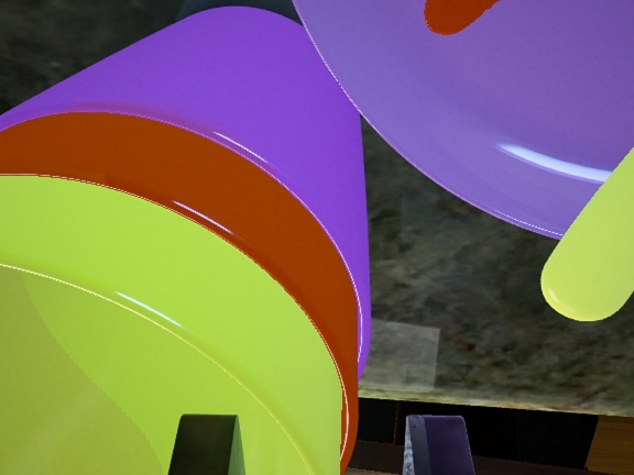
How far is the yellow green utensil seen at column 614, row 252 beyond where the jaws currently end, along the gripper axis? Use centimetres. about 7.1 cm
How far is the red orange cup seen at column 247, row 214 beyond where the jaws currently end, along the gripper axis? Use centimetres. about 1.4 cm
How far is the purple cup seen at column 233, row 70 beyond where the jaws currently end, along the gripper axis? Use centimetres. about 5.4 cm
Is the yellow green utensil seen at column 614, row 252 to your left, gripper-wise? no
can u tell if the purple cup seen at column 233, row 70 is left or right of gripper left
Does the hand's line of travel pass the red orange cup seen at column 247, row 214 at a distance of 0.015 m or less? no
